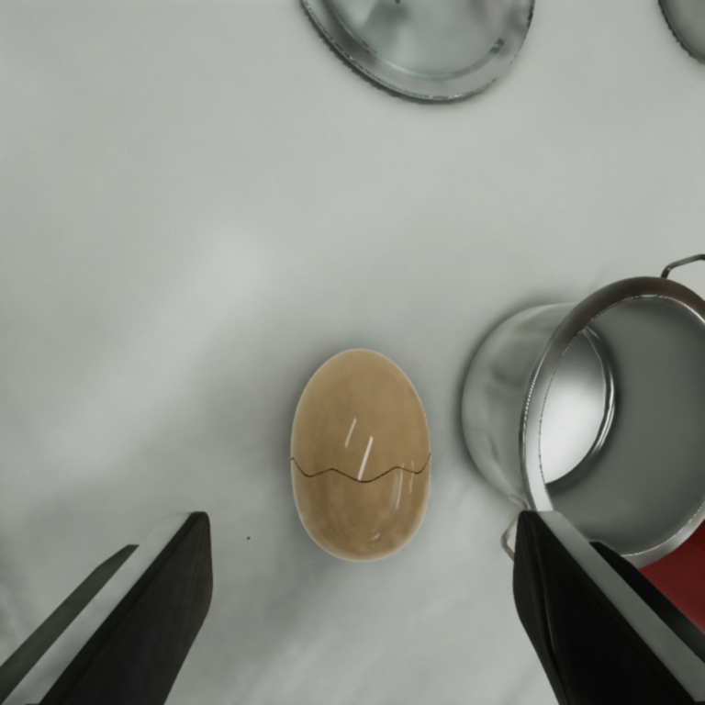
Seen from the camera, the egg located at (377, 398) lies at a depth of 10.3 cm.
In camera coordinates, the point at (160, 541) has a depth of 6.1 cm.
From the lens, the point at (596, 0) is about 16.4 cm away.
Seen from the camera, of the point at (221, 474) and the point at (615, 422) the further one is the point at (615, 422).
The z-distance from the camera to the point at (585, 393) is 17.5 cm.
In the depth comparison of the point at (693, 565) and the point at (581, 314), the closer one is the point at (581, 314).
